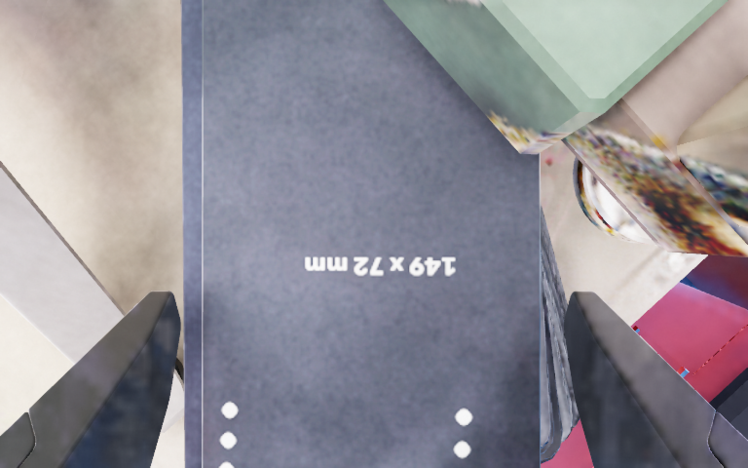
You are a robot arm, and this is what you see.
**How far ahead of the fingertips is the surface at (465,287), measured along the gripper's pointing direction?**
Something like 0.2 inches.

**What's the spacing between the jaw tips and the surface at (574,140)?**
The surface at (574,140) is 2.0 inches away.

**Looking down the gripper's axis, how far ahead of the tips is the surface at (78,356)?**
Roughly 2.2 inches.

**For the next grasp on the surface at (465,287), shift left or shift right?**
It's right for the surface at (465,287).

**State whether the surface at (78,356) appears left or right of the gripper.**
Confirmed: left.

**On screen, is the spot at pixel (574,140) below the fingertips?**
No.

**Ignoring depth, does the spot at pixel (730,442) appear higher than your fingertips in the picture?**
No.

